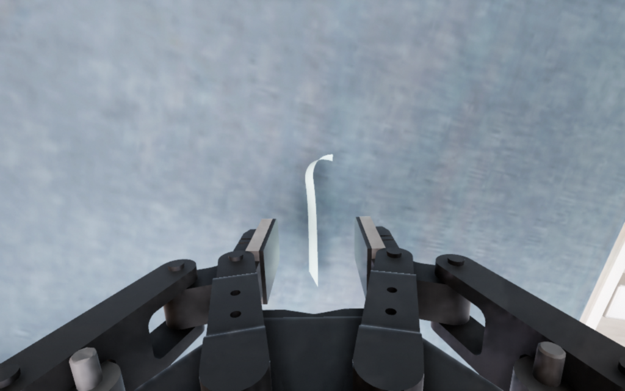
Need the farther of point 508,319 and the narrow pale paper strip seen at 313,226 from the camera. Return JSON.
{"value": "narrow pale paper strip seen at 313,226"}
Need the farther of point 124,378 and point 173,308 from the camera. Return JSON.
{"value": "point 173,308"}
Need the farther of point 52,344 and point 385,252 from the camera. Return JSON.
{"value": "point 385,252"}
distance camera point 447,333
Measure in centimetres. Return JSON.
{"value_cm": 10.6}
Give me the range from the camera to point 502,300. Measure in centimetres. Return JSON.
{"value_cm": 8.7}
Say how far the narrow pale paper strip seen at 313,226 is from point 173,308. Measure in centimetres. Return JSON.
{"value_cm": 8.7}
